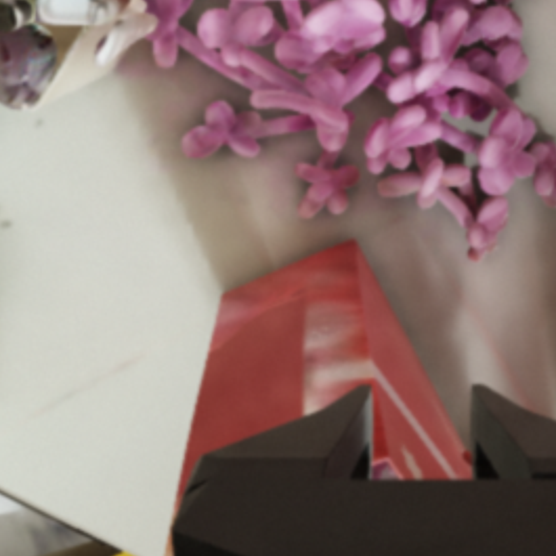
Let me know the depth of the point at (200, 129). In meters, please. 0.440 meters.
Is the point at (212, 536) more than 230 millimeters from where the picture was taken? Nope.
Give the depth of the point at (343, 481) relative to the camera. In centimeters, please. 12.8 centimeters.
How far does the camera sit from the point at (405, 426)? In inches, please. 12.0 inches.
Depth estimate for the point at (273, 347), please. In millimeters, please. 378 millimeters.
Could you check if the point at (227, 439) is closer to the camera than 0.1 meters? Nope.
